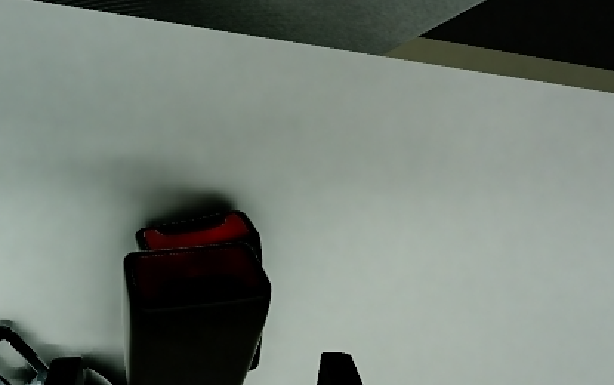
| range to the black seat belt buckle at (190, 363) | 21.5 cm |
| range to the spot at pixel (45, 259) | 24.4 cm |
| range to the spot at pixel (153, 139) | 25.0 cm |
| range to the spot at pixel (9, 348) | 24.8 cm |
| range to the spot at pixel (493, 215) | 33.3 cm |
| range to the spot at pixel (484, 381) | 36.7 cm |
